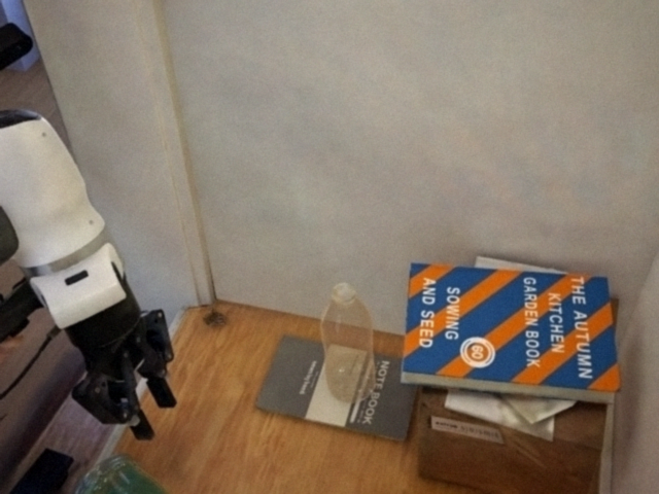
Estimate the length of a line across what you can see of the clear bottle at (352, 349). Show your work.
True span ≈ 6.2 cm
Edges: (324, 351), (372, 348)
Span in pixels = √((372 - 324)² + (351 - 348)²) = 48 px
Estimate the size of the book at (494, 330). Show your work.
True span ≈ 23.2 cm
Edges: (405, 323), (614, 341)
Span in pixels = √((614 - 405)² + (341 - 323)²) = 210 px
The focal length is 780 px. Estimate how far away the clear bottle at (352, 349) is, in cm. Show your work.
Depth = focal length × true span / span in pixels = 780 × 6.2 / 48 = 100.8 cm
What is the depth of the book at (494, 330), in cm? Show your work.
Depth = focal length × true span / span in pixels = 780 × 23.2 / 210 = 86.2 cm
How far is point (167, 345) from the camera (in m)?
0.842
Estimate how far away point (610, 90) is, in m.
0.791
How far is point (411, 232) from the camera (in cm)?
100.3
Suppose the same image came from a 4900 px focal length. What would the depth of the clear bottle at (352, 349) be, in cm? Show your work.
Depth = focal length × true span / span in pixels = 4900 × 6.2 / 48 = 632.9 cm
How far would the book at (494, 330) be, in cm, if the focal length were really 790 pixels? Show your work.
Depth = focal length × true span / span in pixels = 790 × 23.2 / 210 = 87.3 cm
